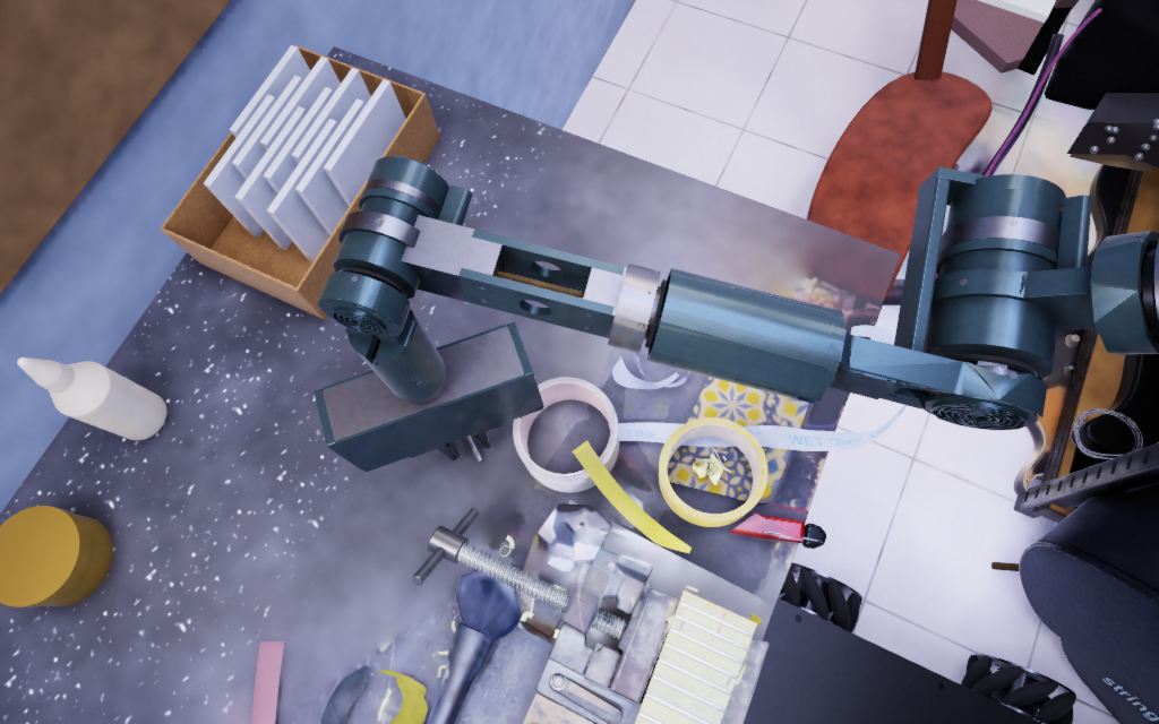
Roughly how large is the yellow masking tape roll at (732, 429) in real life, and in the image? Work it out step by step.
True size ≈ 9.2 cm
Opposite edges: (672, 510), (750, 432)
Apparent size = √((750 - 672)² + (510 - 432)²) = 110 px
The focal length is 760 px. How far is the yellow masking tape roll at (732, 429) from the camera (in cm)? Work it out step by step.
Depth = focal length × true size / apparent size = 760 × 9.2 / 110 = 63.6 cm
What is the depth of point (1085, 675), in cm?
131.9
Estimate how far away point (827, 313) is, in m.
0.400
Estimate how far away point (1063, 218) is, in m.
0.408
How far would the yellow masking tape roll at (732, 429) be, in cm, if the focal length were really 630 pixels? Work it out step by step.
Depth = focal length × true size / apparent size = 630 × 9.2 / 110 = 52.7 cm
